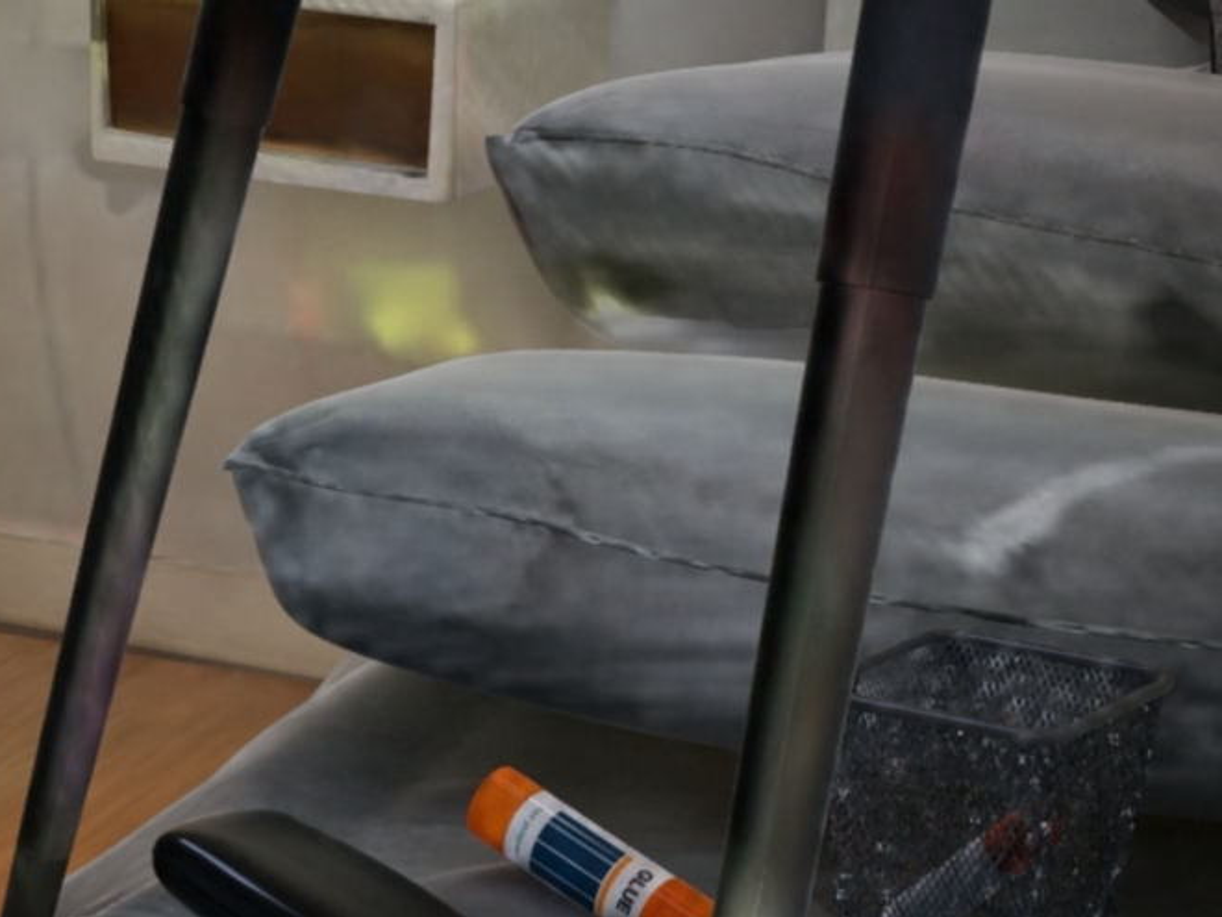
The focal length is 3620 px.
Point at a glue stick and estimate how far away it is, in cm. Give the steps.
Pixel: (508, 817)
Edge pixels: (544, 881), (586, 818)
Size in pixels = sqrt((586 - 544)^2 + (881 - 818)^2) = 76 px
True size: about 2.7 cm
Depth = focal length * true size / size in pixels = 3620 * 2.7 / 76 = 128.6 cm
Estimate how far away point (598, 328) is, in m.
1.635
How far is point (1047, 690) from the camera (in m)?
1.304
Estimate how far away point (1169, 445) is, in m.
1.349
